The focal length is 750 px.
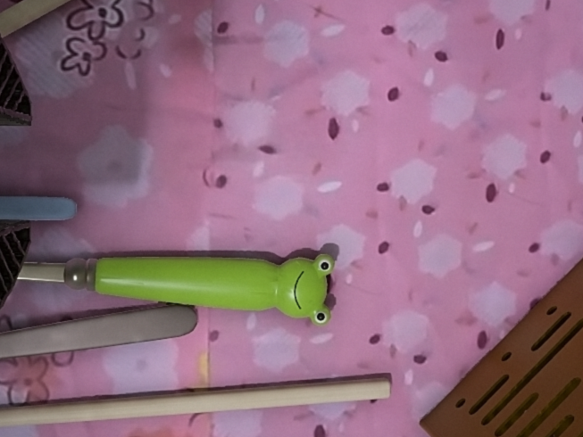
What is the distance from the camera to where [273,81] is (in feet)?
0.83

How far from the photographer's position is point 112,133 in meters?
0.25

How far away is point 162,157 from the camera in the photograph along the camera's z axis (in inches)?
9.85

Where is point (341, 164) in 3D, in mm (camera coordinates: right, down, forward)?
(17, -19, 258)

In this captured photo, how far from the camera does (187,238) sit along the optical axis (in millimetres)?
252

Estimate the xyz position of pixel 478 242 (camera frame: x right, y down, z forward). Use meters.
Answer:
(0.067, 0.008, 0.267)

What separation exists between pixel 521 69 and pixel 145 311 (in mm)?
156

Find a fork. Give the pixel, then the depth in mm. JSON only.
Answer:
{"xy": [222, 275], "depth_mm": 244}

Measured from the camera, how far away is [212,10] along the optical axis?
25.0cm

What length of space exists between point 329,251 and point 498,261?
6.2cm

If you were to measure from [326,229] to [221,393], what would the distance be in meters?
0.07

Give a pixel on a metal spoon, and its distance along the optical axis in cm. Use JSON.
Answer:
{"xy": [95, 332], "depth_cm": 24.4}

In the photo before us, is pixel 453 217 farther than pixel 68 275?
Yes

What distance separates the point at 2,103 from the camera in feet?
0.56

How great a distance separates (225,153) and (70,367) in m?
0.09

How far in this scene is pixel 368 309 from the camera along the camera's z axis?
10.34 inches

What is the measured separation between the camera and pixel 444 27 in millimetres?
260

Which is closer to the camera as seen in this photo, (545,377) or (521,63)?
(545,377)
